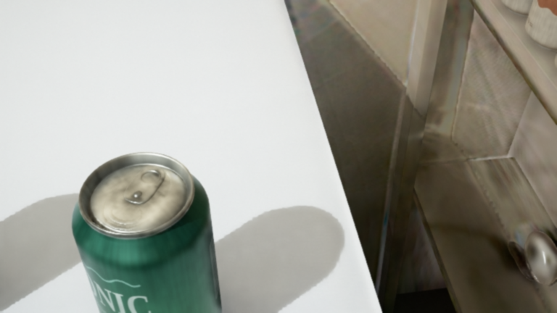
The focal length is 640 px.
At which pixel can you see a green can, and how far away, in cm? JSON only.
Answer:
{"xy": [147, 238], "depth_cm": 28.5}

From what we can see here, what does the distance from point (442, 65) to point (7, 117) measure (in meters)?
0.698

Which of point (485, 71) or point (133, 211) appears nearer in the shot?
point (133, 211)

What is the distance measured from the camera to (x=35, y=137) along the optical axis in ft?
1.664

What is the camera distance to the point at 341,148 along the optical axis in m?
1.111

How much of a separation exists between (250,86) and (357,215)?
739 mm

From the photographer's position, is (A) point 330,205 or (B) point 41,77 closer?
(A) point 330,205

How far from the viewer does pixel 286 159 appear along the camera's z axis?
0.488 meters

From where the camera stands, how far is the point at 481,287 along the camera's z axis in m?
0.958

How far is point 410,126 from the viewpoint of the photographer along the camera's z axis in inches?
39.78

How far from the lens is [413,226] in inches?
51.33

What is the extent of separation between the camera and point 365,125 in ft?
3.552

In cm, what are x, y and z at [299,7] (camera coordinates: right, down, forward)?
(2.9, -21.1, 90.0)

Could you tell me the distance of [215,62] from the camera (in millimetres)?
581

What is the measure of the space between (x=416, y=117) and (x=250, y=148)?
0.558 meters

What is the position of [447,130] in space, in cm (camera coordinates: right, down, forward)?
(29.9, -4.5, 112.2)

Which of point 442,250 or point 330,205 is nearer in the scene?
point 330,205

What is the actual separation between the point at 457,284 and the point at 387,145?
27.9cm
